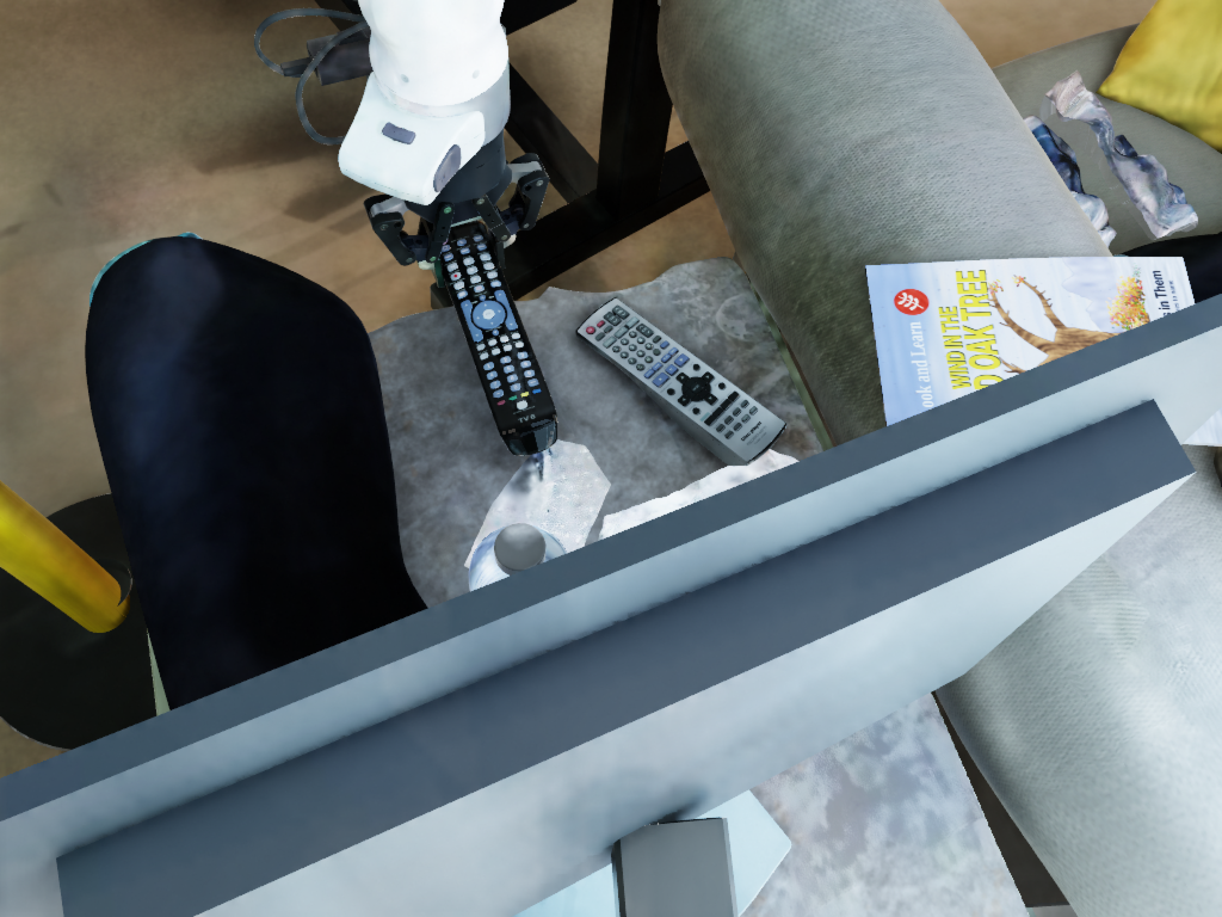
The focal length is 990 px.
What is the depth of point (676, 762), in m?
0.426
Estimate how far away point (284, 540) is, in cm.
60.1
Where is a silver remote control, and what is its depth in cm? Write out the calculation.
Pixel: (723, 407)
Edge pixels: (588, 317), (766, 451)
Size in pixels = sqrt((766 - 588)^2 + (451 - 317)^2) = 223 px
Actual size: about 19.3 cm
Depth = focal length * actual size / size in pixels = 990 * 19.3 / 223 = 85.7 cm
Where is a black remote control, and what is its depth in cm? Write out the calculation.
Pixel: (532, 428)
Edge pixels: (469, 349), (524, 329)
Size in pixels = sqrt((524 - 469)^2 + (349 - 329)^2) = 59 px
Actual size: about 4.7 cm
Depth = focal length * actual size / size in pixels = 990 * 4.7 / 59 = 78.9 cm
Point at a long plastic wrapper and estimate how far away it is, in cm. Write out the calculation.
Pixel: (1073, 123)
Edge pixels: (1052, 87), (1182, 231)
Size in pixels = sqrt((1182 - 1052)^2 + (231 - 87)^2) = 194 px
Actual size: about 21.6 cm
Depth = focal length * actual size / size in pixels = 990 * 21.6 / 194 = 110.2 cm
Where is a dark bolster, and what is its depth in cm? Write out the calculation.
Pixel: (239, 386)
Edge pixels: (109, 488), (385, 415)
Size in pixels = sqrt((385 - 109)^2 + (488 - 415)^2) = 285 px
Actual size: about 17.7 cm
Depth = focal length * actual size / size in pixels = 990 * 17.7 / 285 = 61.5 cm
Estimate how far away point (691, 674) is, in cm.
33.1
